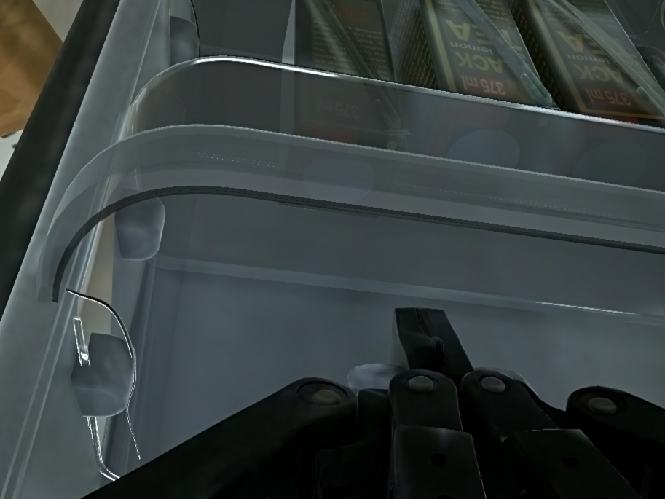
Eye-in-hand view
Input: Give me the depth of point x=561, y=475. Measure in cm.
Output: ~9.4 centimetres
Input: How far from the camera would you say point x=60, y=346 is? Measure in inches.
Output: ~6.7 inches
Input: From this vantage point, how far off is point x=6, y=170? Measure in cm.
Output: ~25.0 centimetres
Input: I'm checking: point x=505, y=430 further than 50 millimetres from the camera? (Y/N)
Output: Y
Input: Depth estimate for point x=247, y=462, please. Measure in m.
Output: ~0.099 metres
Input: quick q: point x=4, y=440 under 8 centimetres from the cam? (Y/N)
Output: N
